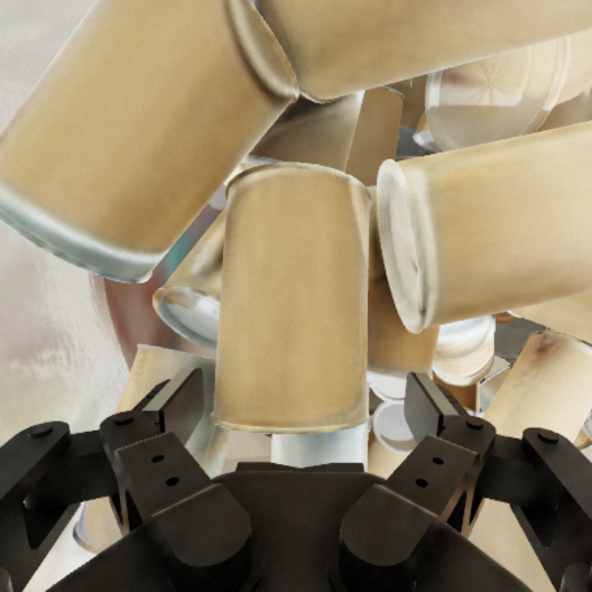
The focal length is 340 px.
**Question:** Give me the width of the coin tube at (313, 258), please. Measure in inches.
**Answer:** Approx. 2.3 inches

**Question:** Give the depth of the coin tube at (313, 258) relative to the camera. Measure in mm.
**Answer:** Approx. 125 millimeters

